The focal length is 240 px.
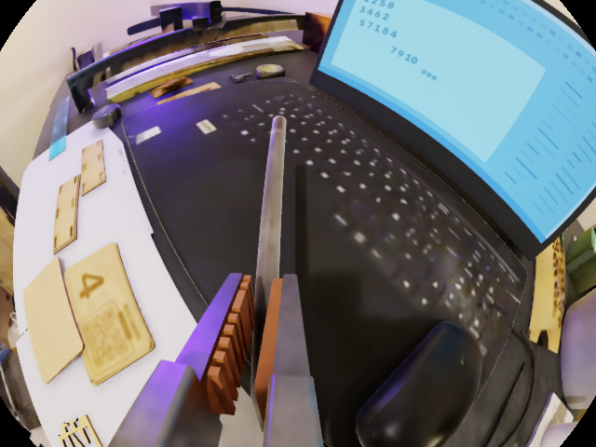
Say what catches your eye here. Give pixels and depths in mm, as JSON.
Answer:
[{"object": "tan wooden side strip", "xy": [61, 226], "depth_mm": 155}, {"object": "plain tan wooden panel", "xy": [52, 329], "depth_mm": 104}, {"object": "white paper sheet", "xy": [102, 216], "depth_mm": 171}, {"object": "black mouse", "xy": [390, 414], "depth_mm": 80}]

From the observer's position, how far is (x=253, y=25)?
1.193ft

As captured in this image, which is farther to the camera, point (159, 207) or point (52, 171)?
point (52, 171)

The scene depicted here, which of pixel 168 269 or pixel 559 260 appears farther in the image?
pixel 559 260

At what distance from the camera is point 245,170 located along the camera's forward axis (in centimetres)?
18.9

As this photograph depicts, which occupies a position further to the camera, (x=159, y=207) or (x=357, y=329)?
(x=159, y=207)

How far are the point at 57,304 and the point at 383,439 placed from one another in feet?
0.806

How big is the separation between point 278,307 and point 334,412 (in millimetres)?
100

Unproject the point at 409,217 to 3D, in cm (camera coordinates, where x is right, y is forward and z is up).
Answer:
(9.2, 18.1, 0.5)

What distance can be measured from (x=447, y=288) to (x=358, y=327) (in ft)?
0.258

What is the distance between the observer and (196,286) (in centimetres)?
13.5

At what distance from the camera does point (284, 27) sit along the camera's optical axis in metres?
0.403

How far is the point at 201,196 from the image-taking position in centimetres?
17.1

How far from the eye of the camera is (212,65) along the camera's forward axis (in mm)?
349

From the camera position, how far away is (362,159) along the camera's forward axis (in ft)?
0.697

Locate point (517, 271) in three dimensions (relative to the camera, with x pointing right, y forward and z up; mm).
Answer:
(220, 162, -48)

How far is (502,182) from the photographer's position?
172 millimetres

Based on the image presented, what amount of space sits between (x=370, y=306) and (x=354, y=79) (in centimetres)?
25.3
